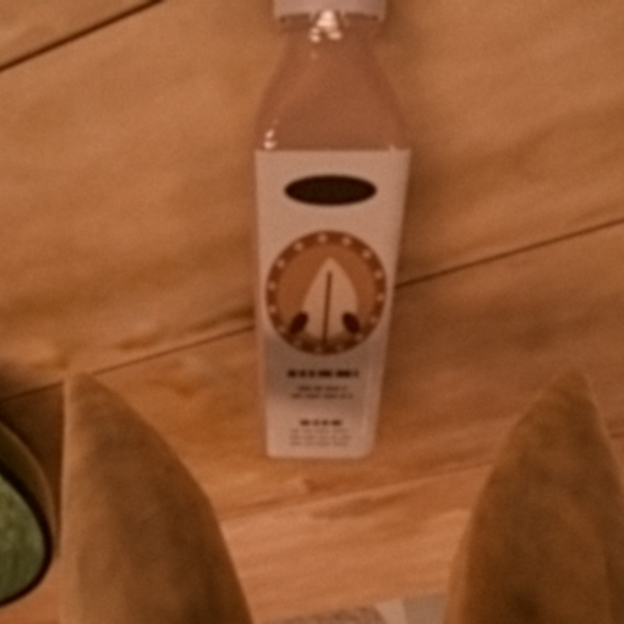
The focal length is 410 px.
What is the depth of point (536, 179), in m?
0.194
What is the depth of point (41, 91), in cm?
17.7
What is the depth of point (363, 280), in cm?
15.7
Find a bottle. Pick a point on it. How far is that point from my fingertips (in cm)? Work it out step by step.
Where the fingertips would meet: at (322, 348), depth ≈ 15.2 cm
Bottle: at (306, 228), depth ≈ 14.7 cm
Forward = object depth - fingertip depth = 14.7 - 15.2 = -0.5 cm
Right of the fingertips ≈ -0.6 cm
Down from the fingertips ≈ -4.3 cm
Straight-line distance = √(forward² + right² + down²) = √((-0.5)² + (-0.6)² + (-4.3)²) = 4.4 cm
